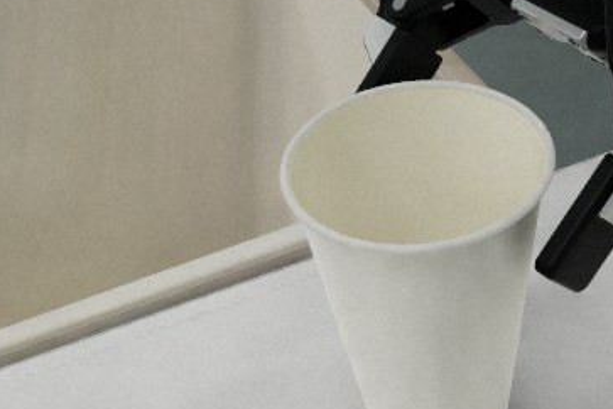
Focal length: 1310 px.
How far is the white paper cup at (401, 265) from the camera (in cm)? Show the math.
True size ≈ 6.6 cm
Endpoints: (310, 247), (526, 290)
Size in pixels = √((526 − 310)² + (290 − 247)²) = 220 px
Distance = focal length × true size / size in pixels = 1310 × 6.6 / 220 = 39.3 cm
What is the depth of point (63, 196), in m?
0.834
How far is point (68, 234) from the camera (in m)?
0.851
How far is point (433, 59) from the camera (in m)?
0.422
